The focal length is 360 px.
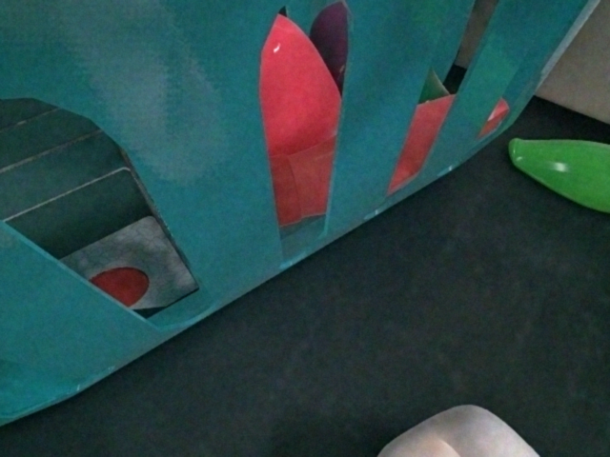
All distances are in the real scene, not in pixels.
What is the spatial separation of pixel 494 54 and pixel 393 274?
0.066 m

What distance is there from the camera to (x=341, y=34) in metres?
0.139

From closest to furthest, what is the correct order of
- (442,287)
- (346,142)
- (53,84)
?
(53,84) → (346,142) → (442,287)

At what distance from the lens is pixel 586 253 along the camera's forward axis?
113 mm

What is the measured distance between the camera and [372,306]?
0.108m

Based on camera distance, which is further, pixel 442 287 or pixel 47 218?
pixel 442 287

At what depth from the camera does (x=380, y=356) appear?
3.90 inches

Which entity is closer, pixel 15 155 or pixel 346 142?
pixel 346 142

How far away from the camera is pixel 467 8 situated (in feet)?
0.422

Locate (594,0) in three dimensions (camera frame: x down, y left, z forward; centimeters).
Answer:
(-5.0, -6.4, 8.0)

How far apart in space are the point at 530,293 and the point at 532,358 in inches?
0.78

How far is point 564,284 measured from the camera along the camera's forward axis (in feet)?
0.352

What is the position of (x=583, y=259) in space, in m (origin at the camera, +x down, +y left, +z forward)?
(0.010, -0.086, 0.112)

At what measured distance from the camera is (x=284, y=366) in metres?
0.100

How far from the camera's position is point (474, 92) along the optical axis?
80 millimetres

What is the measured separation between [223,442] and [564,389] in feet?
0.282

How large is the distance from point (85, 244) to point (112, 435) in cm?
5.1
